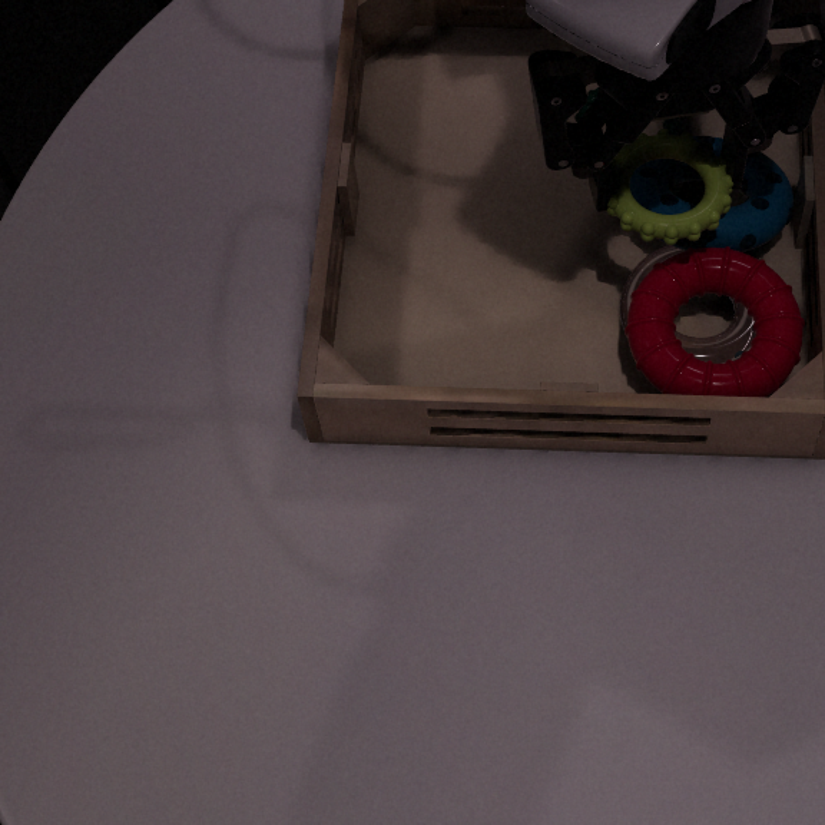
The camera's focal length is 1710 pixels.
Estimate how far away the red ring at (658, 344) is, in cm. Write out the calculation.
True span ≈ 9.3 cm
Opposite edges: (627, 318), (804, 324)
Span in the image = sqrt((804 - 627)^2 + (324 - 318)^2) = 177 px
Depth = focal length * true span / span in the image = 1710 * 9.3 / 177 = 89.8 cm
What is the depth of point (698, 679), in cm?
85.1
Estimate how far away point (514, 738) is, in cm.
83.6
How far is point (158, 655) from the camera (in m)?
0.856
